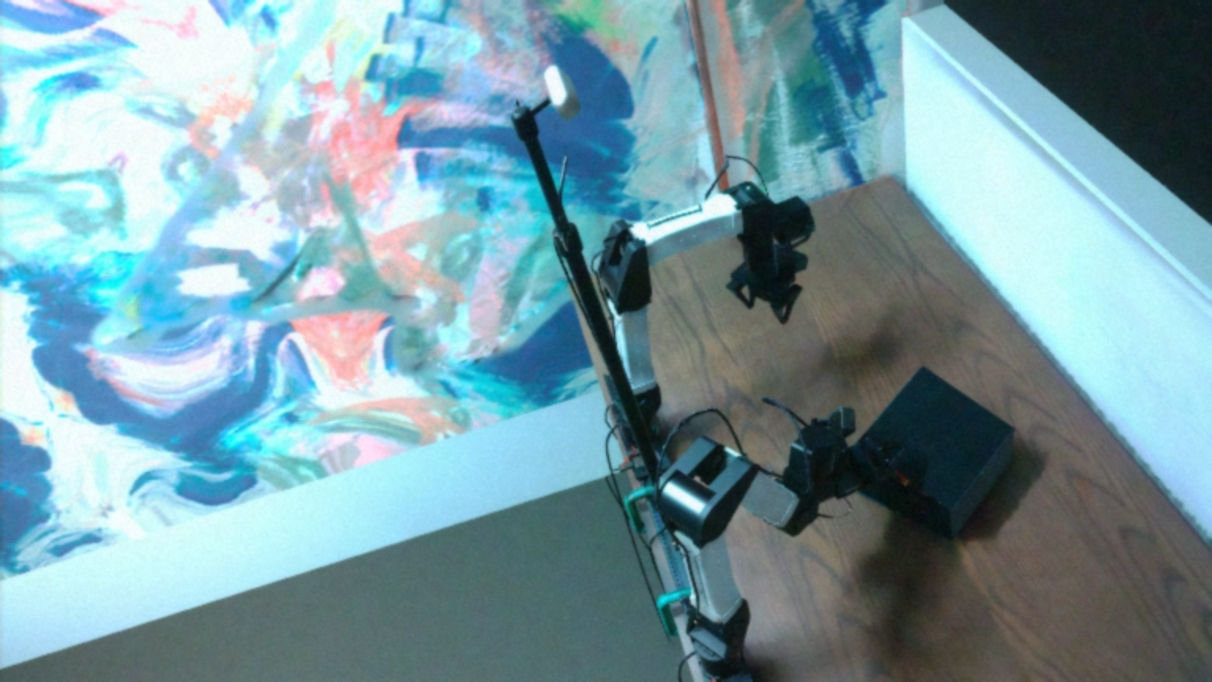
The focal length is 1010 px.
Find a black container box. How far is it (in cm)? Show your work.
Location: (942, 450)
Edges: (893, 511), (970, 398)
Size in the image = sqrt((970 - 893)^2 + (511 - 398)^2) = 137 px
Real size ≈ 23.1 cm
Depth = focal length * real size / size in the image = 1010 * 23.1 / 137 = 170.3 cm
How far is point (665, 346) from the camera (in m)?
2.140
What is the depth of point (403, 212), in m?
2.191
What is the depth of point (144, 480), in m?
2.538
